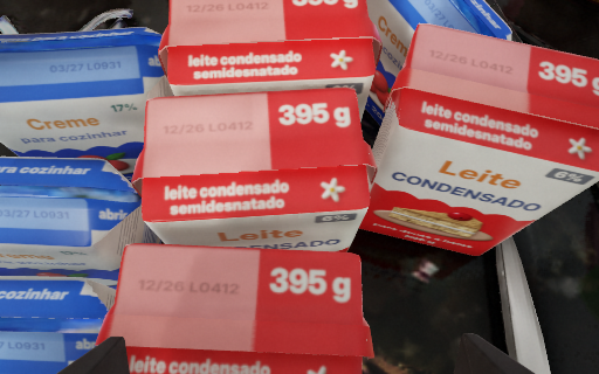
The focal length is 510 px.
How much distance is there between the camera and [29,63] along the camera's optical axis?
0.183 meters

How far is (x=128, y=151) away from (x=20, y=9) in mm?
151

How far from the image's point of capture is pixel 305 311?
0.441 feet

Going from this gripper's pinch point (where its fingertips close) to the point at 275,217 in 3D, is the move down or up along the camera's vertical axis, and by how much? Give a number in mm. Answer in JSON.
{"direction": "up", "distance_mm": 29}

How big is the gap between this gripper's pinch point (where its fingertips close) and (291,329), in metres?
0.019

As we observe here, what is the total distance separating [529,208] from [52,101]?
0.178 metres

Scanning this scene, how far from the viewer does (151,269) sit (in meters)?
0.137

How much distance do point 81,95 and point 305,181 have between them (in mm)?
97

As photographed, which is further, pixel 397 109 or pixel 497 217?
pixel 497 217

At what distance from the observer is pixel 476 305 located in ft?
0.815

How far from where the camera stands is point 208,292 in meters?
0.136

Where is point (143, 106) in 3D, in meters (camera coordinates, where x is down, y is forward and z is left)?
(-0.031, 0.196, 0.060)

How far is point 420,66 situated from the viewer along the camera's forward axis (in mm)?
161

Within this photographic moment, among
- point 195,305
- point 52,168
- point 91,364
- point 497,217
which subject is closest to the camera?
point 91,364

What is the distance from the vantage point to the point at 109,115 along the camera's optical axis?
19.6cm

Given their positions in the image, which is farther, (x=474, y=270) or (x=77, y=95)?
(x=474, y=270)

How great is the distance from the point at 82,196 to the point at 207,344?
7.4cm

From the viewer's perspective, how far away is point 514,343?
0.233 meters

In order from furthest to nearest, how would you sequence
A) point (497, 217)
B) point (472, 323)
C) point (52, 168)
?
1. point (472, 323)
2. point (497, 217)
3. point (52, 168)

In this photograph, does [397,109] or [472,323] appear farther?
[472,323]

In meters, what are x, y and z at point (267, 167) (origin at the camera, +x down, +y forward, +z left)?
(-0.006, 0.147, 0.009)

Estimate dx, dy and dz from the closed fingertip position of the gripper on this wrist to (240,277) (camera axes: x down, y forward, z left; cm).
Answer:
(-1.3, 2.5, 1.4)

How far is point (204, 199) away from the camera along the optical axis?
146 millimetres

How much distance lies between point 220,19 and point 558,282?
0.205 meters

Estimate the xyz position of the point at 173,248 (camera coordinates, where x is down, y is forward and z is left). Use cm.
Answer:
(1.7, 14.0, 3.4)

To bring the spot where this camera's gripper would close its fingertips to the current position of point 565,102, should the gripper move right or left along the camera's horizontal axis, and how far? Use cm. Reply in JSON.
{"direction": "right", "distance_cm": 8.3}

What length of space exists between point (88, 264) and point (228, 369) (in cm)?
9.2
